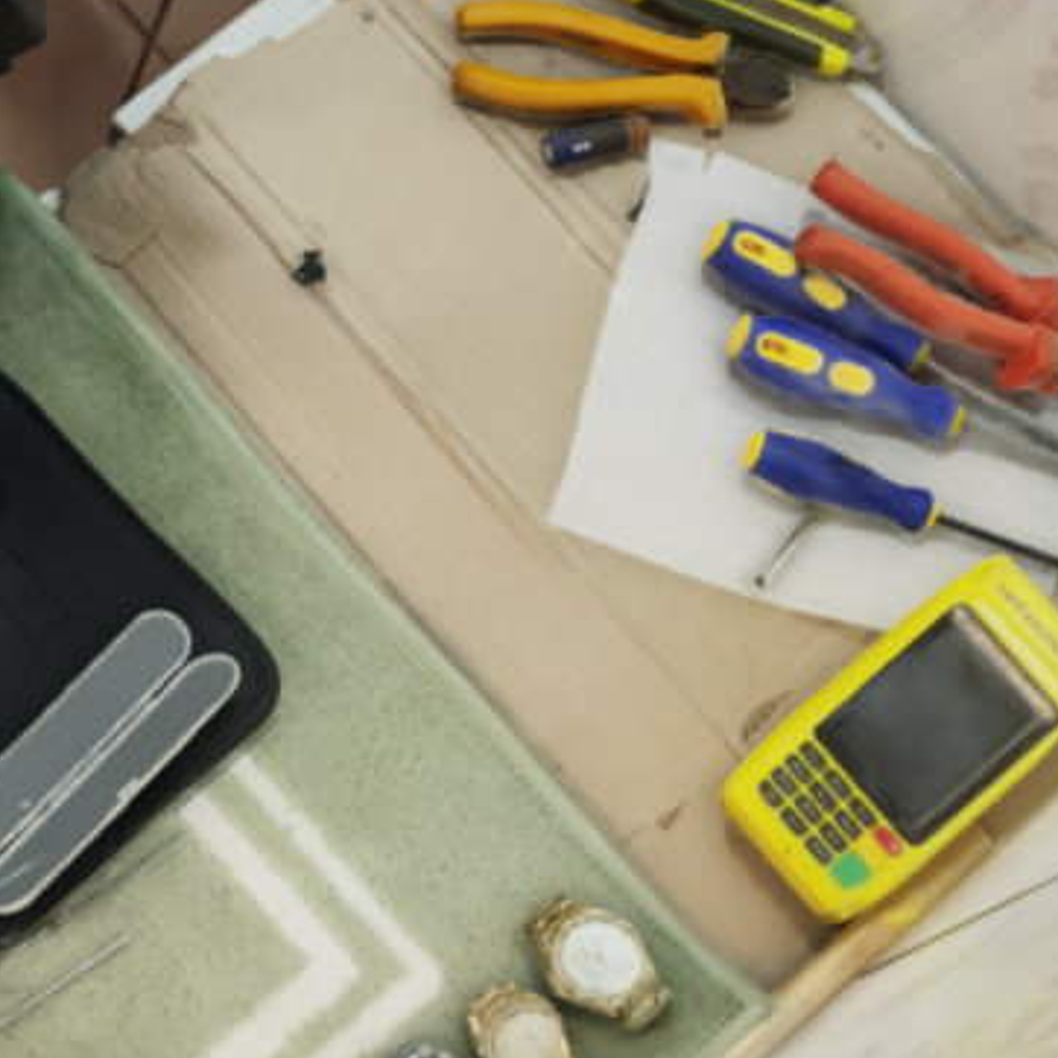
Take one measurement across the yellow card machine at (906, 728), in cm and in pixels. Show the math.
Real size ≈ 8.3 cm
Endpoints: (850, 664), (981, 812)
Apparent size = √((981 − 850)² + (812 − 664)²) = 198 px
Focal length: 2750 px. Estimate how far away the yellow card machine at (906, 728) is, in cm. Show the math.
Distance from the camera = focal length × real size ÷ apparent size = 2750 × 8.3 ÷ 198 = 115.3 cm
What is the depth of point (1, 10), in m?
1.045
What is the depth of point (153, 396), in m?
1.212
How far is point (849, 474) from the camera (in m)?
1.215
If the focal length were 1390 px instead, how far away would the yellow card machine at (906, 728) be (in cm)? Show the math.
Distance from the camera = focal length × real size ÷ apparent size = 1390 × 8.3 ÷ 198 = 58.3 cm
